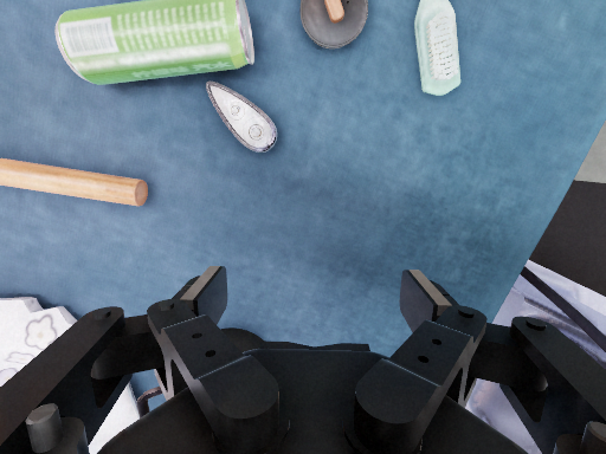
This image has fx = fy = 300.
- up or down in the cam view to aim at the green can
A: down B: up
- B
- Relative move from jaws to the brown wooden stick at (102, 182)?
A: right: 8 inches, up: 1 inch and forward: 6 inches B: right: 8 inches, down: 1 inch and forward: 6 inches C: left: 8 inches, up: 1 inch and forward: 6 inches D: left: 8 inches, down: 1 inch and forward: 6 inches
- C
- how far the light green brush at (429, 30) from gripper fingers
A: 10 inches B: 33 inches C: 18 inches D: 5 inches
- A
- What depth does the camera see the surface at (407, 102) at?
A: 8 inches B: 6 inches C: 4 inches D: 11 inches
- D
- pointing at the surface at (545, 212): required horizontal and vertical move
A: right: 9 inches and up: 0 inches B: left: 9 inches and up: 0 inches
- A
- the surface at (150, 213) relative to the jaws, all three axes please
A: right: 7 inches, up: 0 inches and forward: 7 inches B: left: 7 inches, up: 0 inches and forward: 7 inches
- B
- Looking at the gripper, is the green can off to its left or its right?
A: right B: left
- B
- If you want to line up with the surface at (407, 102), is it a left or a right move?
A: right B: left
- A
